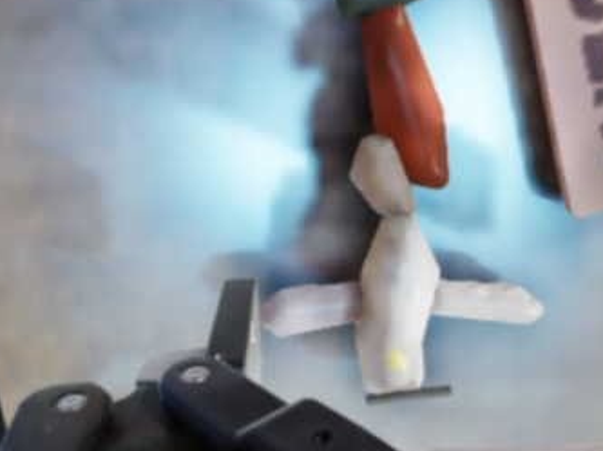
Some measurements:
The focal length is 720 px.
Q: Of the spot at column 486, row 187 and the spot at column 37, row 422, which has the smaller depth? Reply in plain English.
A: the spot at column 37, row 422
Q: Let me know the depth of the spot at column 120, row 187. I need it in centimetres. Reply in plain English.
A: Roughly 16.9 centimeters from the viewpoint.
Q: need distance the spot at column 198, row 100 to the spot at column 114, row 86
I need it in centimetres. Reply in plain English.
A: Close to 1.9 centimeters.
Q: Distance of the spot at column 326, row 140 from the lens? I need it in centimetres. Reply in plain English.
A: Roughly 16.6 centimeters.
Q: What's the range from the camera to the spot at column 198, row 100? I need it in centimetres. Reply in plain English.
A: It's roughly 16.3 centimeters from the lens.
Q: What's the straight distance from the spot at column 326, row 140 over to the spot at column 401, row 71? I need it in centimetres. Reply in plain English.
A: It's about 2.5 centimeters.
Q: From the camera, how far is the spot at column 114, row 86? I need it in centimetres. Reply in plain English.
A: The depth is 16.1 centimeters.
